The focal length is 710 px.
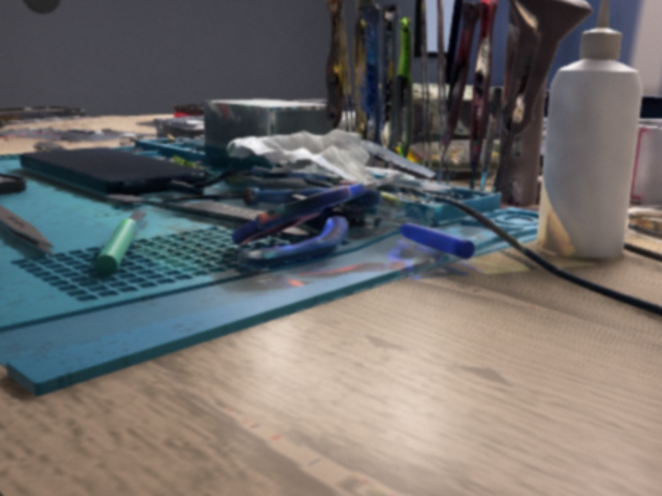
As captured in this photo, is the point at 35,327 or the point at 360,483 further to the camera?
the point at 35,327

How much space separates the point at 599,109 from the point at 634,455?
0.632 feet

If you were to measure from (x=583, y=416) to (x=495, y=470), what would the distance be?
0.039 metres

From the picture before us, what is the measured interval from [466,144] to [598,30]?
205mm

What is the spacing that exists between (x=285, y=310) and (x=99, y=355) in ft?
0.227

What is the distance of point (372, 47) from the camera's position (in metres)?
0.491

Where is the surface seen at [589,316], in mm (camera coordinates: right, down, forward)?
(96, 25, 261)

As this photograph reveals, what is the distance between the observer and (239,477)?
15.9cm

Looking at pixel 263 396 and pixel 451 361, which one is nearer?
pixel 263 396

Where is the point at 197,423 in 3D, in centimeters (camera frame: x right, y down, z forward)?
(-3.4, 4.4, 18.3)

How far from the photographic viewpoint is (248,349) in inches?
9.03

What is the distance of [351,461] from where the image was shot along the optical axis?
0.542ft

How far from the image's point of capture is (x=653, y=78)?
2.470 feet

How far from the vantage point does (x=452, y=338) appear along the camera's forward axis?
0.240 metres

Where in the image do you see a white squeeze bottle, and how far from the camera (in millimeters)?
(589, 160), 322 millimeters

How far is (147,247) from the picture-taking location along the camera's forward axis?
13.48 inches

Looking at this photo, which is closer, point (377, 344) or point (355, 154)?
point (377, 344)

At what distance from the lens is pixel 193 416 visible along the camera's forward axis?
0.187m
